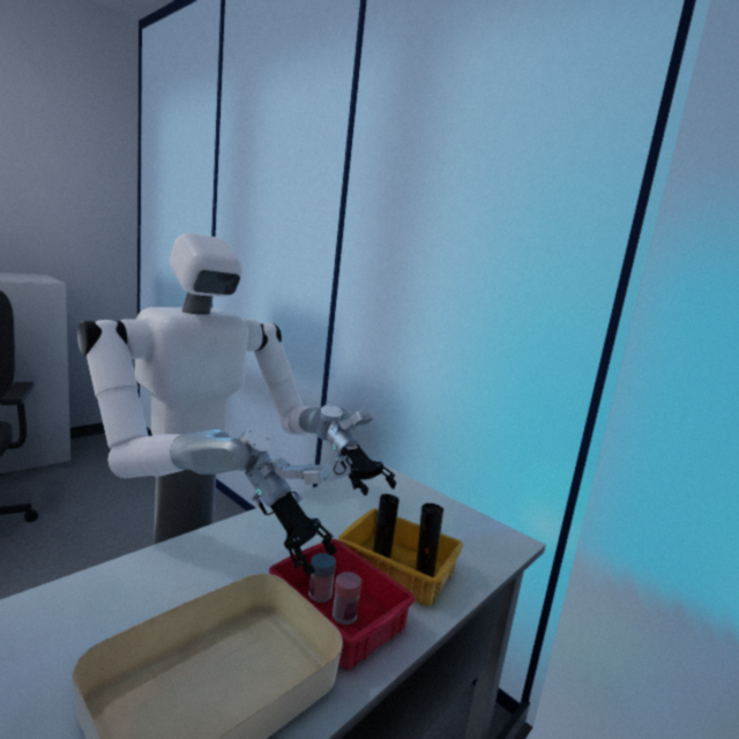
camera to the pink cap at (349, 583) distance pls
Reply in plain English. Its depth is about 908 mm.
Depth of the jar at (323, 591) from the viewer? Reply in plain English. Estimated at 959 mm.
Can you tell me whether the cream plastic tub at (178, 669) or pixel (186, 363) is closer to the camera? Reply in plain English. I'd say the cream plastic tub at (178, 669).
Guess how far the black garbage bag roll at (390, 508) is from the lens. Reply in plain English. Approximately 1068 mm.
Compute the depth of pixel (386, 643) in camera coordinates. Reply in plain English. I'd say 887 mm.
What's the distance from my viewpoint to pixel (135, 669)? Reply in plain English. I'd say 764 mm.
